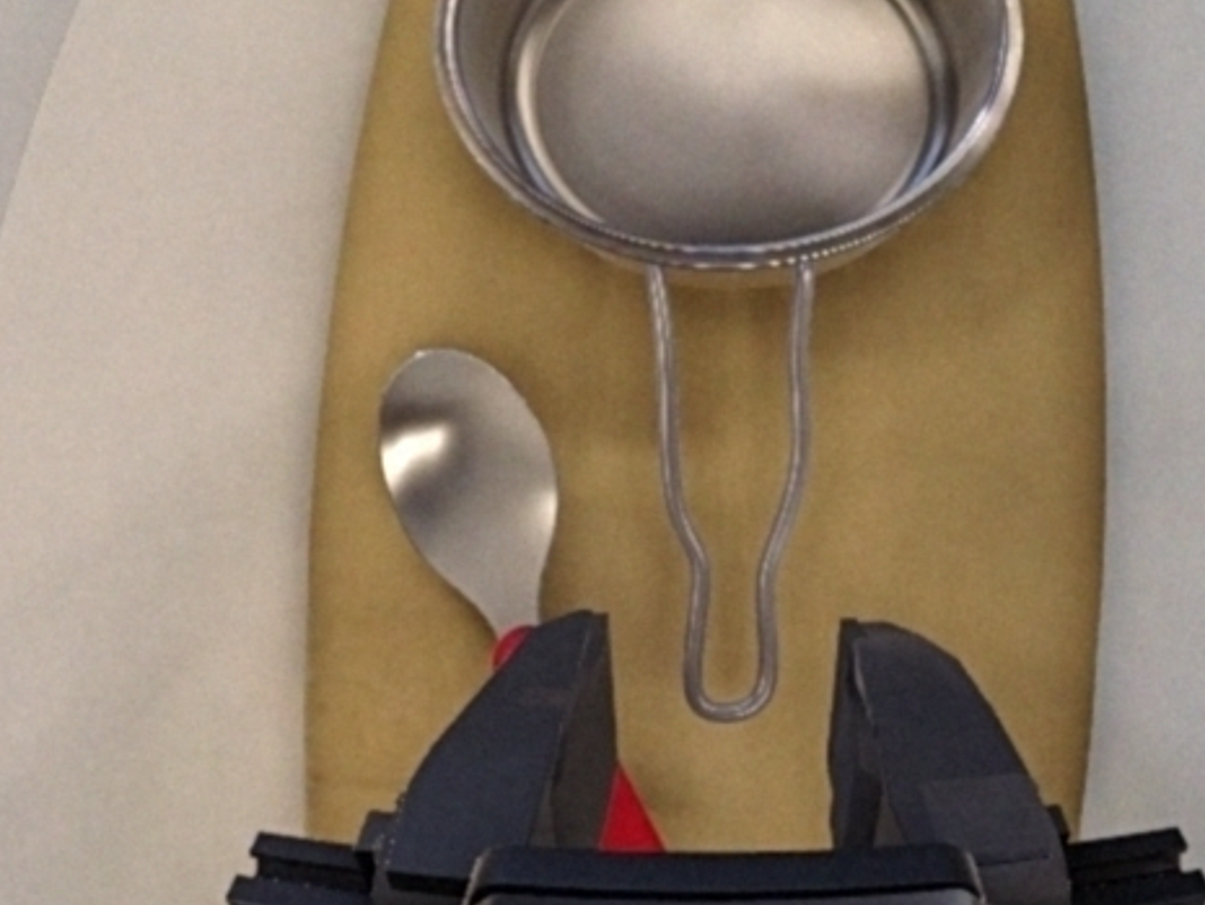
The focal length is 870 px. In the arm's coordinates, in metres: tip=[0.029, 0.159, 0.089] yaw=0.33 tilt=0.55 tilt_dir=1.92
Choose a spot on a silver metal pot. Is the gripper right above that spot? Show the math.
Silver metal pot: pixel (597, 66)
Spot straight below the gripper: (720, 657)
Error right in the picture: about -0.024 m
Error up in the picture: about 0.110 m
Picture right, in the arm's axes = (cos(yaw), sin(yaw)) = (cos(0.33), sin(0.33)) = (0.946, 0.324)
Picture up, in the arm's axes = (-sin(yaw), cos(yaw)) = (-0.324, 0.946)
Move = error right * picture right + error up * picture up = -0.024 * (0.946, 0.324) + 0.110 * (-0.324, 0.946) = (-0.058, 0.096) m
New position = tip + move = (0.029, 0.159) + (-0.058, 0.096) = (-0.029, 0.255) m
Length of the move = sqrt((-0.058)^2 + 0.096^2) = 0.112 m
Lined up (within 0.02 m)? 0.112 >= 0.02, so no
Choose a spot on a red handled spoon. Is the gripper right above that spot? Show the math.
Red handled spoon: pixel (462, 434)
Spot straight below the gripper: (720, 657)
Error right in the picture: about -0.045 m
Error up in the picture: about 0.039 m
Picture right, in the arm's axes = (cos(yaw), sin(yaw)) = (cos(0.33), sin(0.33)) = (0.946, 0.324)
Picture up, in the arm's axes = (-sin(yaw), cos(yaw)) = (-0.324, 0.946)
Move = error right * picture right + error up * picture up = -0.045 * (0.946, 0.324) + 0.039 * (-0.324, 0.946) = (-0.055, 0.022) m
New position = tip + move = (0.029, 0.159) + (-0.055, 0.022) = (-0.026, 0.181) m
Length of the move = sqrt((-0.055)^2 + 0.022^2) = 0.059 m
Lined up (within 0.02 m)? 0.059 >= 0.02, so no
